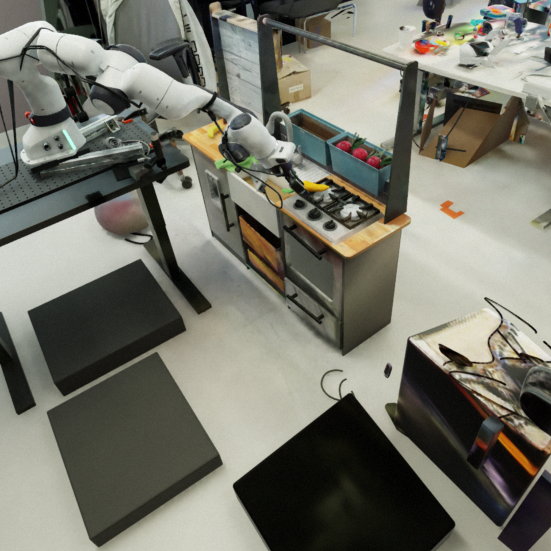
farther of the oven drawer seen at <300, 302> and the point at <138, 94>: oven drawer seen at <300, 302>
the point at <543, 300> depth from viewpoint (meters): 2.03
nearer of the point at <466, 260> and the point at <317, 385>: point at <317, 385>
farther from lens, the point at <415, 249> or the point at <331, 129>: point at <415, 249>
